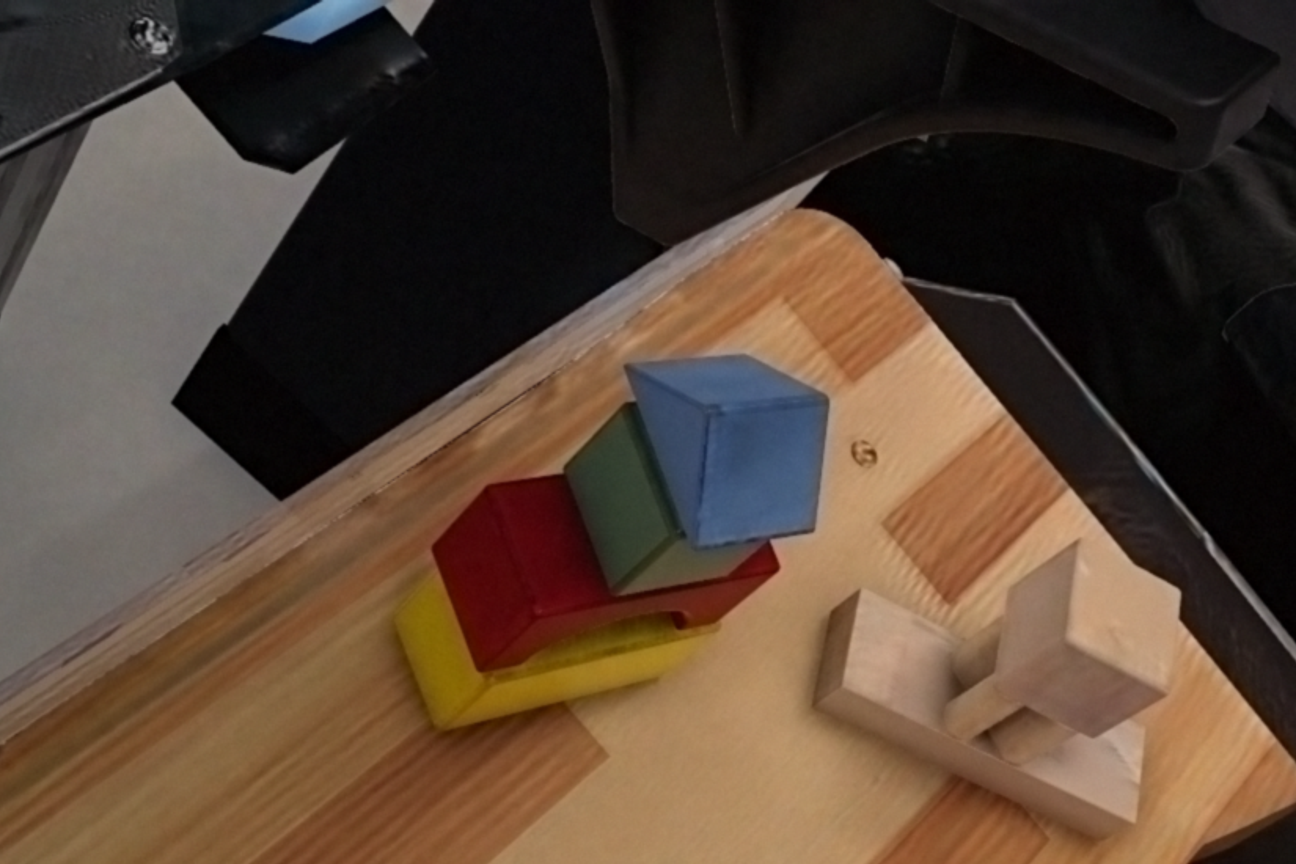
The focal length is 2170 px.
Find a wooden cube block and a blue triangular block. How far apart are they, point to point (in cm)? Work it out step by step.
Wooden cube block: pixel (1080, 629), depth ≈ 48.6 cm
Blue triangular block: pixel (745, 453), depth ≈ 40.8 cm
Difference across the image ≈ 7.6 cm
Depth difference = 48.6 − 40.8 = 7.8 cm
Total distance = √(difference across the image² + depth difference²) = √(7.6² + 7.8²) = 10.9 cm
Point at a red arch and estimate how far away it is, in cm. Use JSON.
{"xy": [508, 610], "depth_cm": 42.7}
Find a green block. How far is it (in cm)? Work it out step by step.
Location: (599, 487)
Opposite edges: (578, 449), (701, 581)
Apparent size = √((701 − 578)² + (581 − 449)²) = 180 px
Actual size ≈ 3.6 cm
Depth = focal length × actual size / apparent size = 2170 × 3.6 / 180 = 43.4 cm
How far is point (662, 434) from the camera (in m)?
0.411
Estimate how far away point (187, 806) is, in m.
0.428
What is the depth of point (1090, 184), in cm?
70.8
